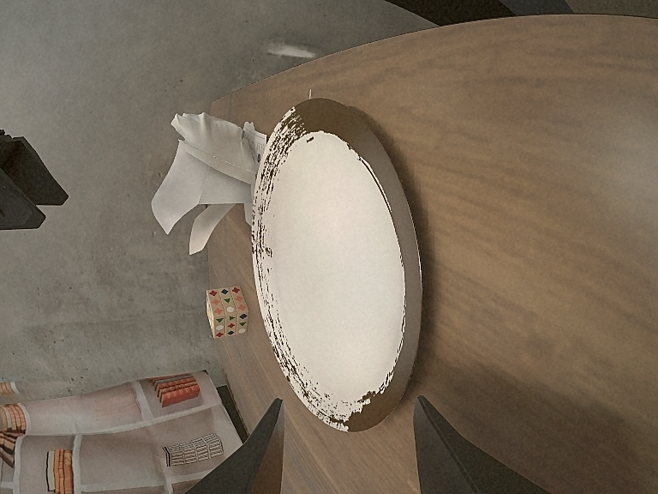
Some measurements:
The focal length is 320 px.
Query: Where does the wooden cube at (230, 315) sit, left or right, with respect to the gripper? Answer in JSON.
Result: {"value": "left"}
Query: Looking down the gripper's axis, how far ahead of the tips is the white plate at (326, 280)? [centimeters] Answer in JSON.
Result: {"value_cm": 14.2}
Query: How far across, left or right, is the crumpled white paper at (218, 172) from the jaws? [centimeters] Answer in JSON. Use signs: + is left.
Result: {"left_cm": 12.3}
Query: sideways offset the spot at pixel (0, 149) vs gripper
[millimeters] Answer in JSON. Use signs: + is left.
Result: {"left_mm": 284}
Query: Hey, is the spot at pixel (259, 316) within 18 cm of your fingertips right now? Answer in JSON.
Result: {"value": false}
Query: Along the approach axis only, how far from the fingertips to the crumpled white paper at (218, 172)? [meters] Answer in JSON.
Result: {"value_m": 0.218}
